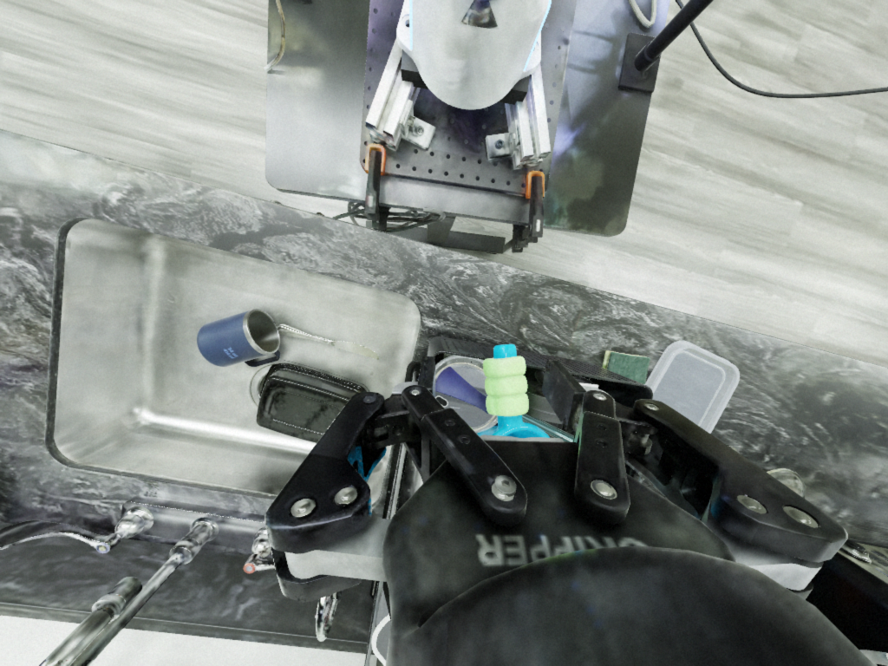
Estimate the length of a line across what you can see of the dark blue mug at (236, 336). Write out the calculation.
Real size ≈ 8.9 cm
Opposite edges: (231, 315), (244, 362)
Size in pixels = √((244 − 231)² + (362 − 315)²) = 49 px
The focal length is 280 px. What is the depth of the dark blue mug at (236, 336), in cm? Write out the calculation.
Distance = focal length × real size ÷ size in pixels = 280 × 8.9 ÷ 49 = 50.9 cm
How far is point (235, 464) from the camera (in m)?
0.531
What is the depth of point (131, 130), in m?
1.118
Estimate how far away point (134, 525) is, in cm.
42.8
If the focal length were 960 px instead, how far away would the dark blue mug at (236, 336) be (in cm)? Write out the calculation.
Distance = focal length × real size ÷ size in pixels = 960 × 8.9 ÷ 49 = 174.4 cm
